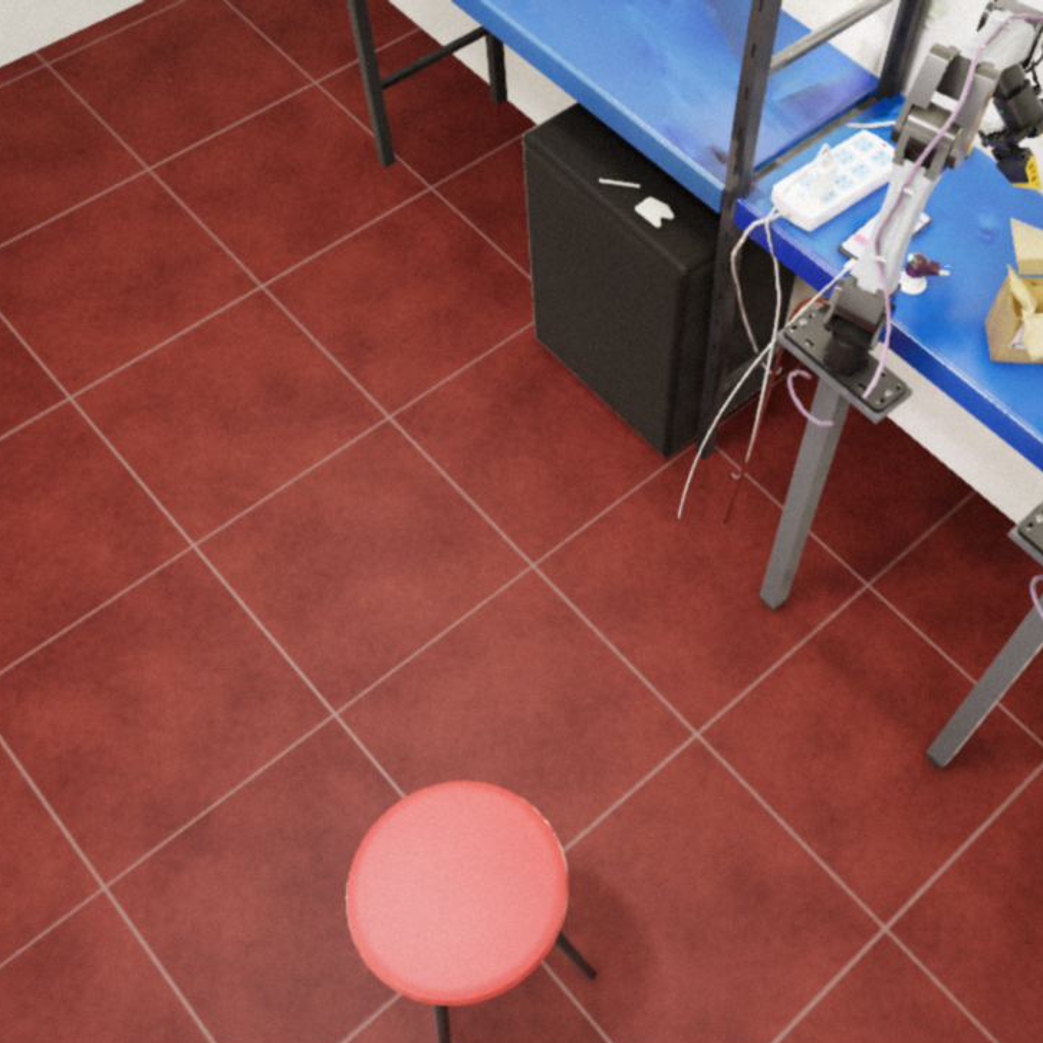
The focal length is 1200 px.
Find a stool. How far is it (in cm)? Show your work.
Location: (469, 904)
Opposite edges: (371, 969), (561, 848)
Span in pixels = √((561 - 371)² + (969 - 848)²) = 225 px
True span ≈ 31.2 cm
Depth = focal length × true span / span in pixels = 1200 × 31.2 / 225 = 166.4 cm
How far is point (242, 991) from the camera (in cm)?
208.0
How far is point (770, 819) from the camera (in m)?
2.274
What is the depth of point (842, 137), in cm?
206.5
